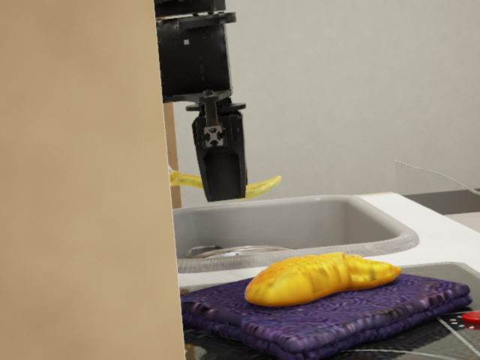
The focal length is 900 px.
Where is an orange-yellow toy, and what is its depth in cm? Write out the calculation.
Pixel: (326, 272)
Edge pixels: (246, 289), (392, 264)
Apparent size = √((392 - 246)² + (289 - 264)²) = 148 px
Actual size ≈ 7.0 cm
Distance from the camera = focal length · actual size / apparent size = 900 · 7.0 / 148 = 42.6 cm
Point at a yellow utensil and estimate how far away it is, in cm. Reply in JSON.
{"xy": [251, 189], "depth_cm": 54.6}
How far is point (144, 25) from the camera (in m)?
0.194
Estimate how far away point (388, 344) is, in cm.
36.2
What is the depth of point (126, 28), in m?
0.194
